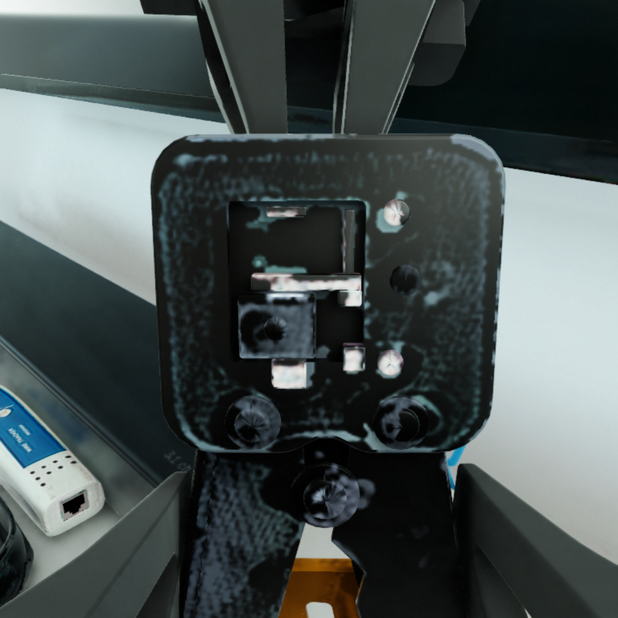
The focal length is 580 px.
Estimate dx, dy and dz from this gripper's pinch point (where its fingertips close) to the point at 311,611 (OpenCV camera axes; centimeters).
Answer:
(-0.2, 11.3, 17.2)

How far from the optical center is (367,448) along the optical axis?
9.2 centimetres

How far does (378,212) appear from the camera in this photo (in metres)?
0.09

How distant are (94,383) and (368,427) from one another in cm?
30.7

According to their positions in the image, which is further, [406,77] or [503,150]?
[503,150]

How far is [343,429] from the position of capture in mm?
92

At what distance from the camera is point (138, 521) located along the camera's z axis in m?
0.09

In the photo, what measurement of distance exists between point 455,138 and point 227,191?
3.4 centimetres

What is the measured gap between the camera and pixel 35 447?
1.168ft

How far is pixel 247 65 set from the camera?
0.12 metres

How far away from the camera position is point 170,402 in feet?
0.30

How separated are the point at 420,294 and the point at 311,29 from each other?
104 millimetres

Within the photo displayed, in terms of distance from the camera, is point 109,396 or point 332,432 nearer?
point 332,432

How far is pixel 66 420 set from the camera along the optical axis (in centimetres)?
35.3

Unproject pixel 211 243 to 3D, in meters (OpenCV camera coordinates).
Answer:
(-0.014, -0.010, 0.086)

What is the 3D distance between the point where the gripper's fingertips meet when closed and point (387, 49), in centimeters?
9.0

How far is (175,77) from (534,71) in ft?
1.11

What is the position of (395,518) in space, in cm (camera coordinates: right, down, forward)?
(1.5, 3.5, 9.8)

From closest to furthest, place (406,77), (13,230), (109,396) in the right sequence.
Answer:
1. (406,77)
2. (109,396)
3. (13,230)

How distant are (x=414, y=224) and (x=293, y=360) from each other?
0.03 metres

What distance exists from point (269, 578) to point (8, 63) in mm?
883

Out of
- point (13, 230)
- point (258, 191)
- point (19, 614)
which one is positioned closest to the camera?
point (19, 614)

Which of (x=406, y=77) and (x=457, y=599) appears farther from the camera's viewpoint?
(x=406, y=77)

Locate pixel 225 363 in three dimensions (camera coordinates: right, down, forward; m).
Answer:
(-0.013, 0.008, 0.090)

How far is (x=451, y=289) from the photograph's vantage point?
88 millimetres

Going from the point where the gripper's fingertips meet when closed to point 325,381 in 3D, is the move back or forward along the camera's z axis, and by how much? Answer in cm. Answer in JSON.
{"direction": "back", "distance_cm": 2.2}

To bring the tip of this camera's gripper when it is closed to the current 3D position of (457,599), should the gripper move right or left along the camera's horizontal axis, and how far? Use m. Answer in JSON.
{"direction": "right", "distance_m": 0.023}
